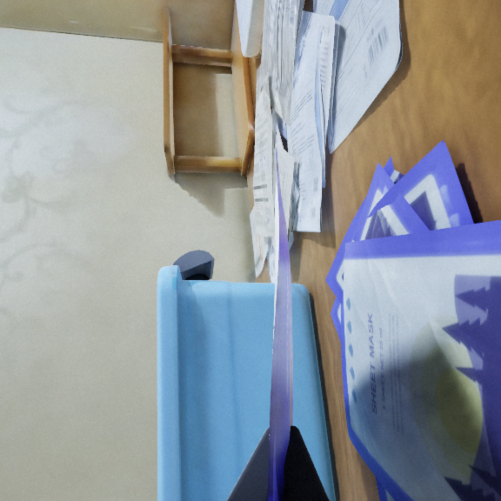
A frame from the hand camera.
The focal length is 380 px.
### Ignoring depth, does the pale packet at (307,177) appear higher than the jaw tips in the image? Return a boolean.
True.

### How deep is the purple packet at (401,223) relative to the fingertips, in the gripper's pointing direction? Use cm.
Looks like 8.4 cm.

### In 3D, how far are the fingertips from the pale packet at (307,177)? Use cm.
24.1 cm away.

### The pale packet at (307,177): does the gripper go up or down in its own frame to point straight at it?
The gripper should go up.

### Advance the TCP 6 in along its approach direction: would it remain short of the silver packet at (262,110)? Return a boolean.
true

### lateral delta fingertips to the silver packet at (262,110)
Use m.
Best guess: 0.031 m to the left.

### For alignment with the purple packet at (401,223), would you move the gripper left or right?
Right, as far as I can tell.

